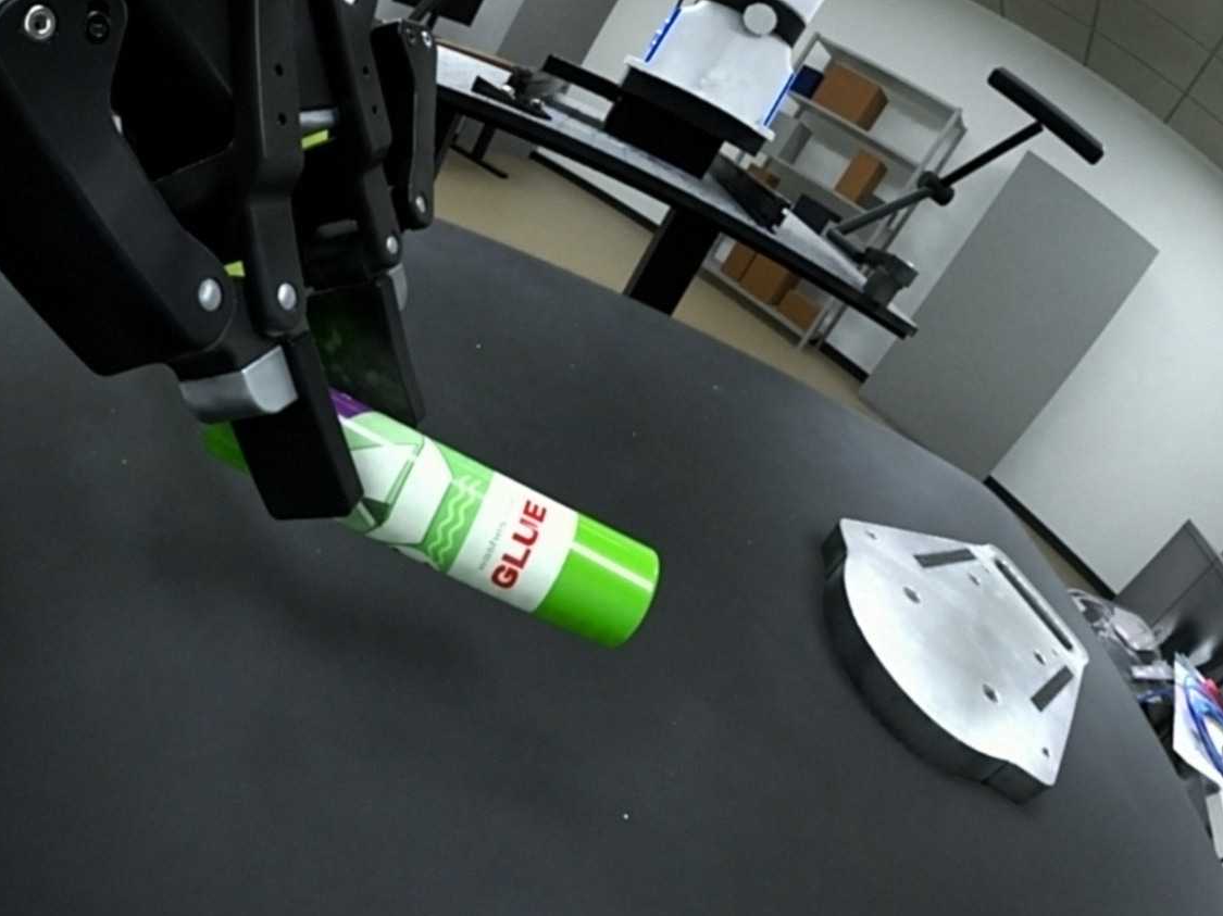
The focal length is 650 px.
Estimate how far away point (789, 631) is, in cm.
28.7
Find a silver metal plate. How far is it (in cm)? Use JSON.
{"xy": [976, 688], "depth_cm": 29.4}
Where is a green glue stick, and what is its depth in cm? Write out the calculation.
Location: (444, 503)
Edges: (405, 555), (457, 452)
Apparent span = √((457 − 405)² + (555 − 452)²) = 115 px
Real span ≈ 2.5 cm
Distance from the camera = focal length × real span ÷ apparent span = 650 × 2.5 ÷ 115 = 14.1 cm
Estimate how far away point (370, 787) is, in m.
0.143
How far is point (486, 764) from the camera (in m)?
0.166
